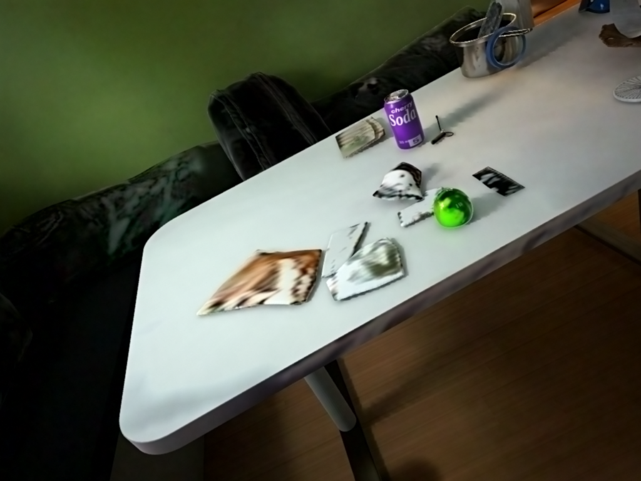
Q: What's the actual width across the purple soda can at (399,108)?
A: 6.5 cm
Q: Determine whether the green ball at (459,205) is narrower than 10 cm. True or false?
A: true
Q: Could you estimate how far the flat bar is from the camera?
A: 81.7 cm
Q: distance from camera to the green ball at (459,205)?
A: 73.3 cm
